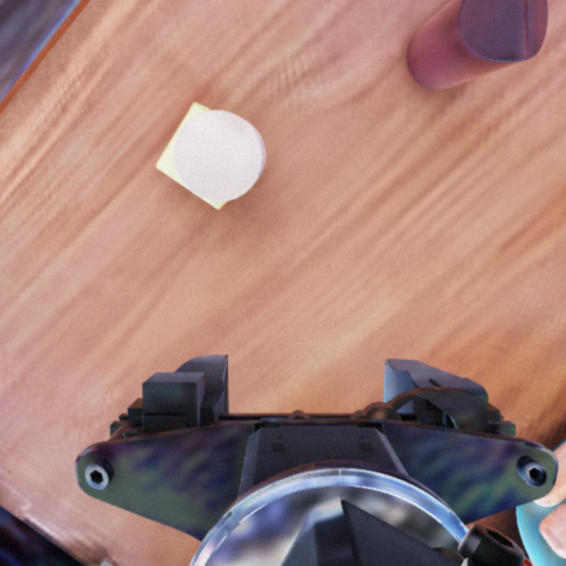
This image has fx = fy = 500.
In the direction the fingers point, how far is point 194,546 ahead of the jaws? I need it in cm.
10.1 cm
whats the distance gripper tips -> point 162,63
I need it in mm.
148 mm
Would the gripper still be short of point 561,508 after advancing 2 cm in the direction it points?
yes
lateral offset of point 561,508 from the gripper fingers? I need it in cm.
right by 11.4 cm
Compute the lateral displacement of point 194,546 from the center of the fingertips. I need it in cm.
left by 5.6 cm
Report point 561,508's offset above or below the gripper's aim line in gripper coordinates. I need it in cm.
down by 6.3 cm
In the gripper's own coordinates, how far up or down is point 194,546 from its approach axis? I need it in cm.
down by 11.5 cm
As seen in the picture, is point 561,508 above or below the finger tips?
below
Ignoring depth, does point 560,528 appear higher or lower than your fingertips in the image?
lower
